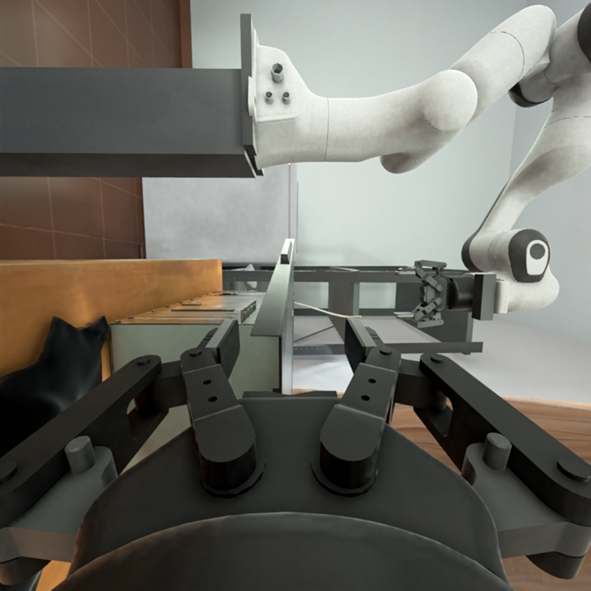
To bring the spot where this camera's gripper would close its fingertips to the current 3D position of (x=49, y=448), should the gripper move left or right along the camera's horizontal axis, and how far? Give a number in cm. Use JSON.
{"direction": "left", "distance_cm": 5.8}

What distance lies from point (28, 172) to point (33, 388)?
67.0 cm

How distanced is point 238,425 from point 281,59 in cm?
61.3

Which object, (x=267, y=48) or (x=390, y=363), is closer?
(x=390, y=363)

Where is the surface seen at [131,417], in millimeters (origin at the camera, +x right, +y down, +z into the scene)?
(-63, 47, 101)

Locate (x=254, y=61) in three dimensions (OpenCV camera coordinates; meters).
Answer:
(-0.070, -0.404, 0.457)

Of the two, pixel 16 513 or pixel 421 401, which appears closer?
pixel 16 513

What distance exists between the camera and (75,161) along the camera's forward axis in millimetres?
519

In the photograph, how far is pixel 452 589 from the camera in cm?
2.4

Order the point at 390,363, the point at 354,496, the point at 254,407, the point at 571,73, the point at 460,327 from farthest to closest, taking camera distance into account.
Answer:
1. the point at 460,327
2. the point at 571,73
3. the point at 390,363
4. the point at 254,407
5. the point at 354,496

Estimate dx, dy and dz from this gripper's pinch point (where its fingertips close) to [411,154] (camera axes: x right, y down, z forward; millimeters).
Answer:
(232, -302, 371)

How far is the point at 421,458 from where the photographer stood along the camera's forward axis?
0.063 m

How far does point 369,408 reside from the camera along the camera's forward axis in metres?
0.070

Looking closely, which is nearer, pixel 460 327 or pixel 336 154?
pixel 336 154

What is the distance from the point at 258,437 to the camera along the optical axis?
69 mm

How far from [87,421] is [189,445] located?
1.24 inches

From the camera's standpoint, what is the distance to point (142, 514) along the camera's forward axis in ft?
0.168

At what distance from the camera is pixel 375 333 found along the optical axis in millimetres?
139

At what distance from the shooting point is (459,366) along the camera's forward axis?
3.89 inches

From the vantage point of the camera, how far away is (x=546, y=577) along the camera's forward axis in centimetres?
36.5

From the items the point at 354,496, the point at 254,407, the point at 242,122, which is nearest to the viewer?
the point at 354,496

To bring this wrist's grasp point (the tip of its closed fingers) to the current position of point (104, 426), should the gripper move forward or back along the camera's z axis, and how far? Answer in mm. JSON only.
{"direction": "back", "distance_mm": 77}

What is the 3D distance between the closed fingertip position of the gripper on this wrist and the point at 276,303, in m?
0.022

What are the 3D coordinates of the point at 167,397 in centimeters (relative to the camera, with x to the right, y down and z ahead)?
(-5.1, 4.0, 10.4)

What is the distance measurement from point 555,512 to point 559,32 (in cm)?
82.5

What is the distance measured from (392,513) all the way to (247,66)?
591 mm

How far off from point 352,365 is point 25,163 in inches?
29.55
